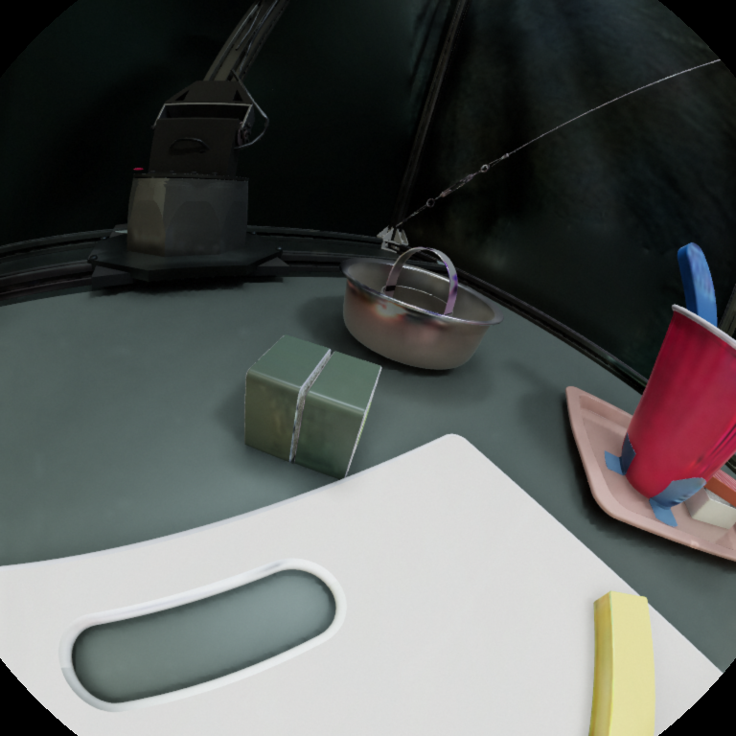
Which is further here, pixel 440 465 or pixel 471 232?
pixel 471 232

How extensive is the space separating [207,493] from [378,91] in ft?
2.031

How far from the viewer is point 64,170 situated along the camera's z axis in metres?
0.227

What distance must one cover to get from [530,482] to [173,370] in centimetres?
19.5

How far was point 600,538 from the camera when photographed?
11.6cm

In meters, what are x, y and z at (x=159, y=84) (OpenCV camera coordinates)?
(-0.298, -0.405, 0.264)

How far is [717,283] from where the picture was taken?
0.734 ft

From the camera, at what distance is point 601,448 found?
18.0 cm

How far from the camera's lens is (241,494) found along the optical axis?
0.340 feet

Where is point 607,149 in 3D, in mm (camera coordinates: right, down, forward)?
(341, -311, 295)

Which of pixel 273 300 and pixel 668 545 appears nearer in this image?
pixel 668 545

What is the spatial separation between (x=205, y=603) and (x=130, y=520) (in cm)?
3.8

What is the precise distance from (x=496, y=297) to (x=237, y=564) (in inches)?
19.60

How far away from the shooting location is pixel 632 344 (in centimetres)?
33.7

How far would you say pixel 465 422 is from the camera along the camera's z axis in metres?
0.177

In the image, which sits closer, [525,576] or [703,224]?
[525,576]

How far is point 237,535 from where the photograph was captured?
85 mm
